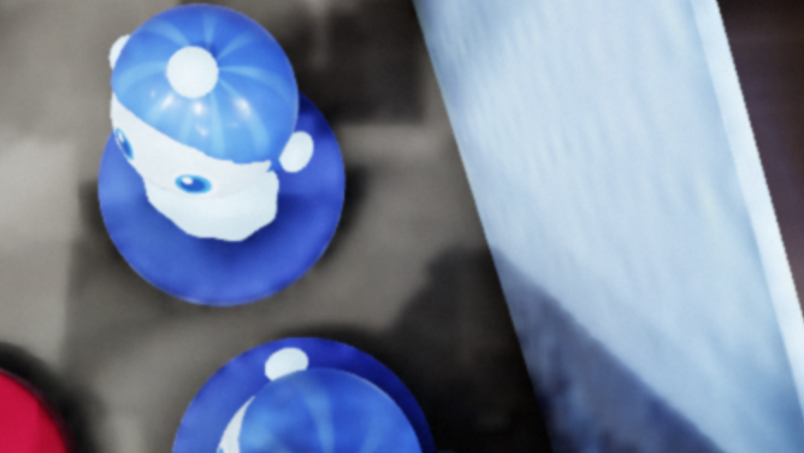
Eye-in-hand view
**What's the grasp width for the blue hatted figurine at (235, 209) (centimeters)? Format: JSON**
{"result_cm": 4.3}

